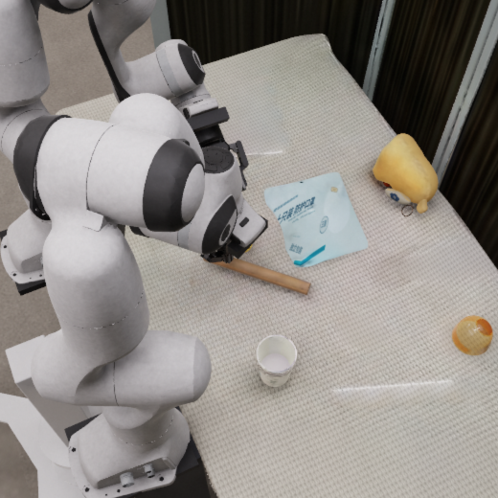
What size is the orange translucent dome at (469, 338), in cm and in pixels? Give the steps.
Real span ≈ 7.9 cm
Endpoints: (459, 349), (487, 321)
Apparent span = √((487 - 459)² + (349 - 321)²) = 40 px
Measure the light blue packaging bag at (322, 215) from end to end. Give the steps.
Real span ≈ 17.9 cm
Endpoints: (282, 232), (351, 203)
Apparent span = √((351 - 282)² + (232 - 203)²) = 75 px
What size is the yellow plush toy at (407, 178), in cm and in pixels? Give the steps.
Real span ≈ 17.5 cm
Endpoints: (386, 145), (427, 208)
Apparent span = √((427 - 386)² + (208 - 145)²) = 75 px
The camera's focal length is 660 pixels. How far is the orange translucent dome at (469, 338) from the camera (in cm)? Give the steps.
Distance = focal length · real span / apparent span = 660 · 7.9 / 40 = 130.3 cm
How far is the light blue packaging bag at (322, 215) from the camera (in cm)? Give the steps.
Distance = focal length · real span / apparent span = 660 · 17.9 / 75 = 157.5 cm
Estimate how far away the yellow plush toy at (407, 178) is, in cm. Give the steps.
Distance = focal length · real span / apparent span = 660 · 17.5 / 75 = 154.0 cm
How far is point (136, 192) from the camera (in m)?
0.696
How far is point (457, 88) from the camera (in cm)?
148.4
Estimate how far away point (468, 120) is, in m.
1.491
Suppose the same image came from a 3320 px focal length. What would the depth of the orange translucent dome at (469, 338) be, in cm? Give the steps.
Distance = focal length · real span / apparent span = 3320 · 7.9 / 40 = 655.7 cm
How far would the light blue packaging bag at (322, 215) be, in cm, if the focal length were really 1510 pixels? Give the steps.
Distance = focal length · real span / apparent span = 1510 · 17.9 / 75 = 360.4 cm
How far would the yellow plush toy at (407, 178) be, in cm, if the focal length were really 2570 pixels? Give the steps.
Distance = focal length · real span / apparent span = 2570 · 17.5 / 75 = 599.7 cm
